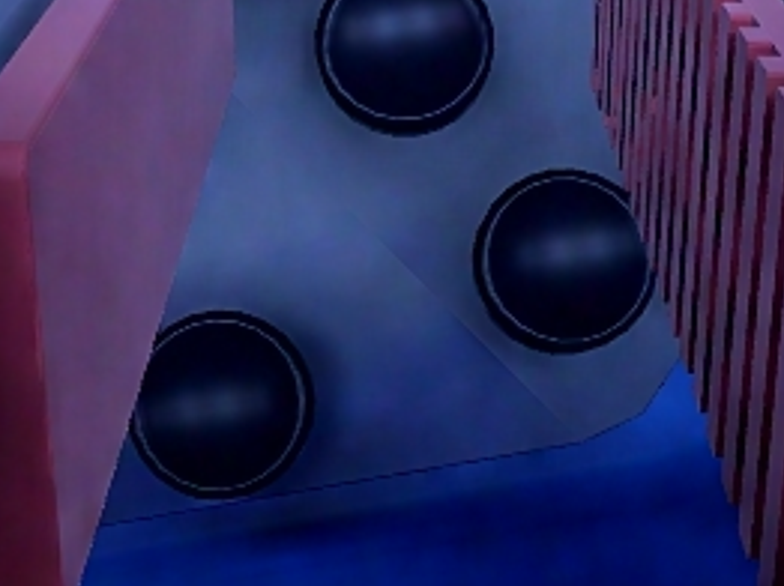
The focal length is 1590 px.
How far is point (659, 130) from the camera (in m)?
0.094
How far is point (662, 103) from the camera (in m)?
0.093
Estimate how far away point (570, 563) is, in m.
0.131
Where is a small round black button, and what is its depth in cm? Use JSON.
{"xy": [408, 67], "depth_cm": 14.4}
